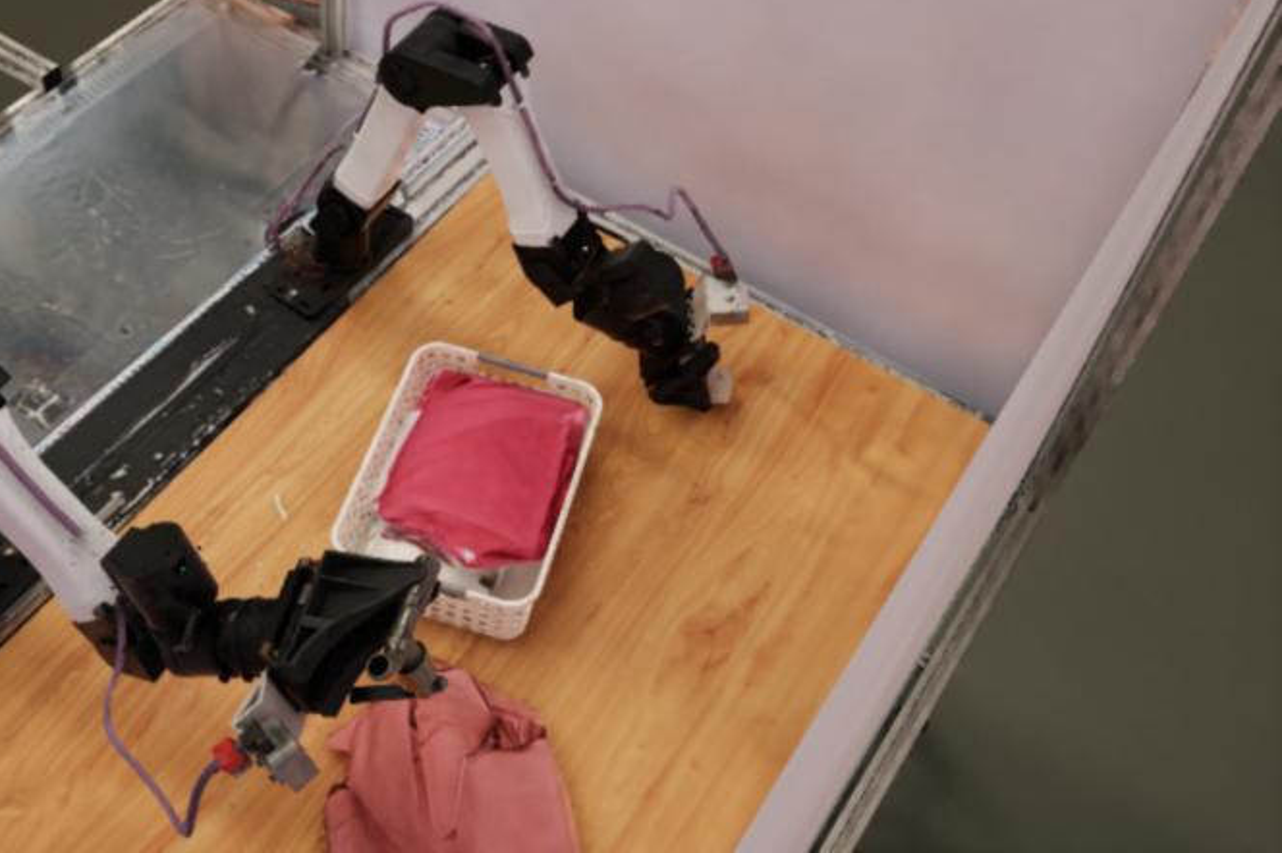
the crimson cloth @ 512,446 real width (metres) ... 0.2
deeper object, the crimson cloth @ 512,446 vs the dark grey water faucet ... crimson cloth
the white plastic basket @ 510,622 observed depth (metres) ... 1.6
